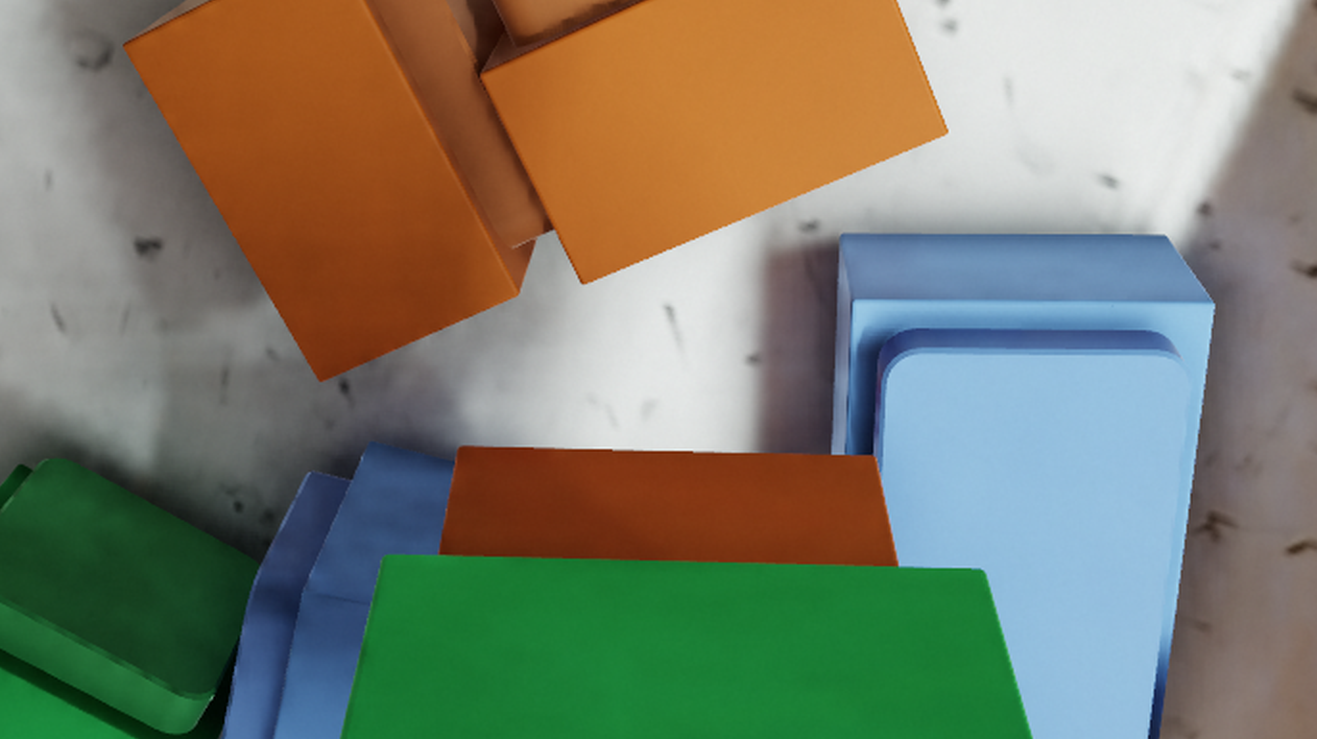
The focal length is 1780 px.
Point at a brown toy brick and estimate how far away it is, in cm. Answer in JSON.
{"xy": [290, 123], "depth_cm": 14.1}
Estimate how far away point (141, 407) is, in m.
0.187
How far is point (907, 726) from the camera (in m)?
0.081
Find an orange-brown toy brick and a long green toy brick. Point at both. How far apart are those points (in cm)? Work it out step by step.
Orange-brown toy brick: pixel (734, 14), depth ~ 13.5 cm
Long green toy brick: pixel (626, 636), depth ~ 8.7 cm
Gap across the image ~ 4.2 cm
Depth gap = 13.5 - 8.7 = 4.8 cm
Distance = sqrt(gap across the image**2 + depth gap**2) = sqrt(4.2**2 + 4.8**2) = 6.4 cm
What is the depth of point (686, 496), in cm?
12.8
